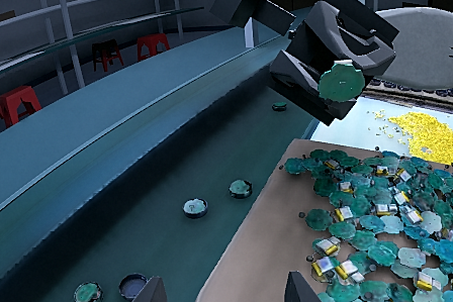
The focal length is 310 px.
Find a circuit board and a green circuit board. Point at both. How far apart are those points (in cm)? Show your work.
Circuit board: pixel (333, 82), depth: about 14.6 cm
Green circuit board: pixel (319, 215), depth: about 28.8 cm
Offset in the image plane: about 8.8 cm
Depth offset = 28.8 - 14.6 = 14.2 cm
Straight-line distance = sqrt(offset in the image plane^2 + depth offset^2) = sqrt(8.8^2 + 14.2^2) = 16.7 cm
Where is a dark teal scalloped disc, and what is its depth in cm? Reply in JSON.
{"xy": [423, 202], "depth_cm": 27.8}
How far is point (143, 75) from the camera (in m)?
0.96
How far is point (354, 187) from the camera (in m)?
0.32
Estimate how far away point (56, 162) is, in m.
0.52
